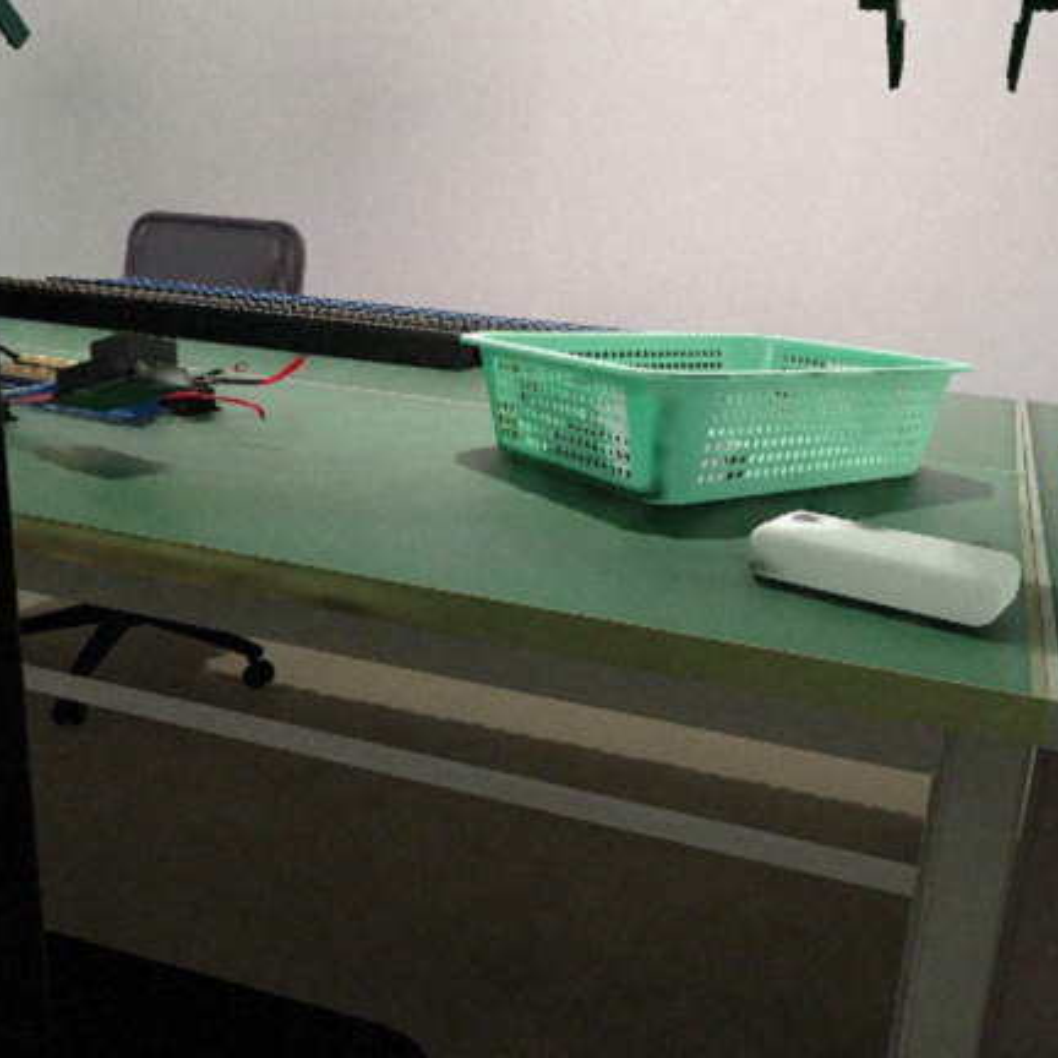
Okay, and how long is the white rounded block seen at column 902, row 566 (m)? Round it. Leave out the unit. 0.16
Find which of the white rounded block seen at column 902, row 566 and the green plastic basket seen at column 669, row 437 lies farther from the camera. green plastic basket
